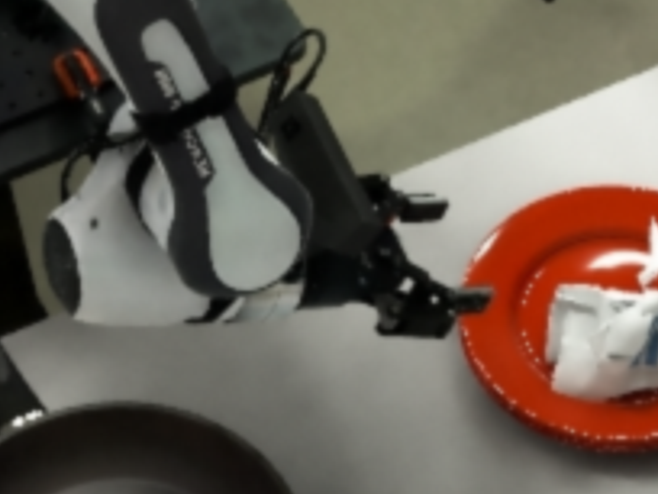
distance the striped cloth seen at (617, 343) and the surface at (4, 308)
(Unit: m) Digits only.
0.62
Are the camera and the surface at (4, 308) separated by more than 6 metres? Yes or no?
No.
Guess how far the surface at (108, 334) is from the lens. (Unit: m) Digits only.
2.09
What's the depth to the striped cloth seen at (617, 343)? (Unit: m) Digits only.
1.96
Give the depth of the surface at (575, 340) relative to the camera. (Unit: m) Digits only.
1.99
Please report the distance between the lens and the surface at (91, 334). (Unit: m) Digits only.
2.09
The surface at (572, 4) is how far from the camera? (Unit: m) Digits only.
3.53
